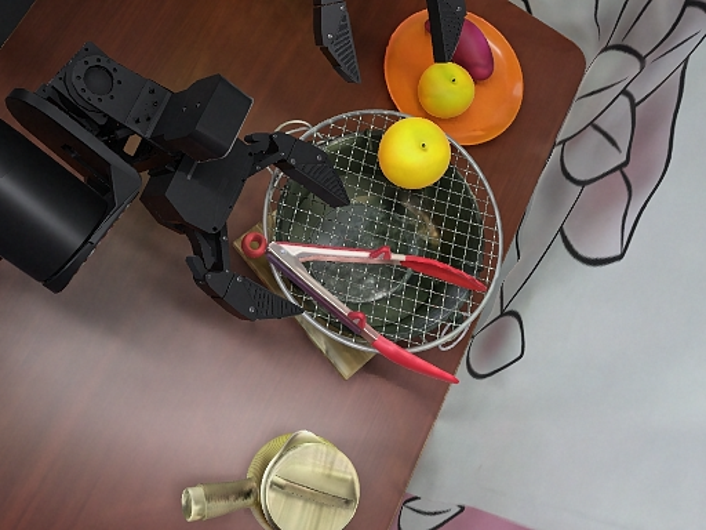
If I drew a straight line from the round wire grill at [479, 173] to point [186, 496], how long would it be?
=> Roughly 46.1 cm
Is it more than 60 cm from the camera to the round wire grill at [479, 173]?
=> Yes
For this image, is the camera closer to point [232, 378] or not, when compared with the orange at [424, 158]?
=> No
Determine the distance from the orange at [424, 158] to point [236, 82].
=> Roughly 33.7 cm
